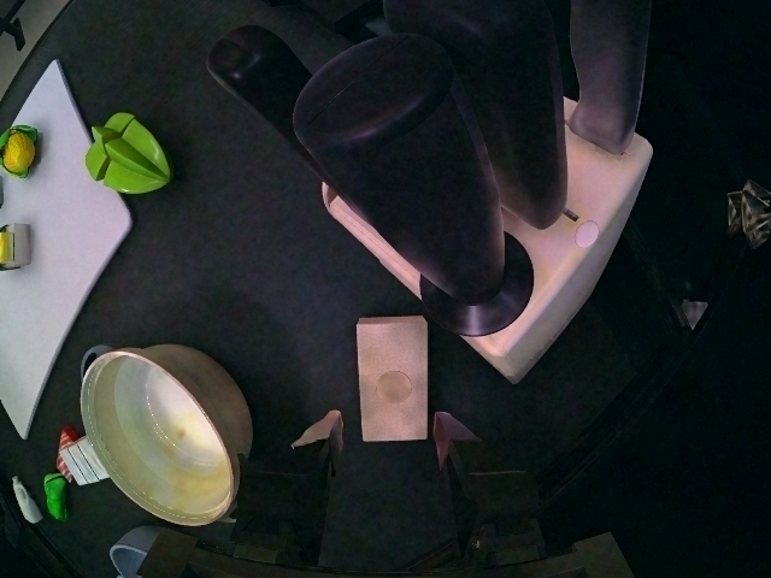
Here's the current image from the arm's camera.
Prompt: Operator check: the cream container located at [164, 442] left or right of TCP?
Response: left

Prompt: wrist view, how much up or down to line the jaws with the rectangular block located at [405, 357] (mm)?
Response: 28 up

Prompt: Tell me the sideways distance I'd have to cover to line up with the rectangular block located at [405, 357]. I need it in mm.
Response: 9 right

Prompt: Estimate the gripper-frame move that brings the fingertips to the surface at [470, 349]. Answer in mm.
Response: 51 right / 21 up / 42 forward

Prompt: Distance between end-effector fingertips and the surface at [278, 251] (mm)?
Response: 118

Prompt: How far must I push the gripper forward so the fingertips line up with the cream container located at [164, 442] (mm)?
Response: 22

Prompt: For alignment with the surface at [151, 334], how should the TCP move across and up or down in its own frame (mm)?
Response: 172 left / 26 up

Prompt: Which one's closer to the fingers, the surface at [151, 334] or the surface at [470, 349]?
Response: surface at [470, 349]

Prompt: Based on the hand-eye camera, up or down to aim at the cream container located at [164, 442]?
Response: down

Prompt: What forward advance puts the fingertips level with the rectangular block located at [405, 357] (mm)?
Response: 20

